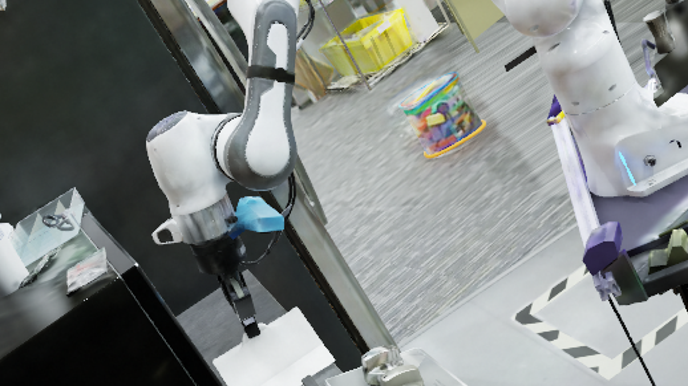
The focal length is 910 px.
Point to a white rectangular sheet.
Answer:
(292, 345)

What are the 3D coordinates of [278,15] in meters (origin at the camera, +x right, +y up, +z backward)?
(-0.091, 0.240, -1.247)

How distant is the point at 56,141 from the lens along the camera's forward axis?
168.0cm

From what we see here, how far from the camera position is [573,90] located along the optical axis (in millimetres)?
1391

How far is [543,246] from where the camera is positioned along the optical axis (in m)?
3.122

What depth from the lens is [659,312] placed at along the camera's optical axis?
2526 millimetres

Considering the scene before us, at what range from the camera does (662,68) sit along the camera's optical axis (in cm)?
80.9

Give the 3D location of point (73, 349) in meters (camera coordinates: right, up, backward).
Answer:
(-0.348, -0.202, -1.142)

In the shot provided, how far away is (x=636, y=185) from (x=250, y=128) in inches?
23.42

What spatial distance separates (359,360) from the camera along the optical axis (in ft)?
6.483

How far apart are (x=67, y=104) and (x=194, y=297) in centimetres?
46.3

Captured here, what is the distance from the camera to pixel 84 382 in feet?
3.783

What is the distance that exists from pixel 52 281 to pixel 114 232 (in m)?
0.459

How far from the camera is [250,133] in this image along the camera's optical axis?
1226mm
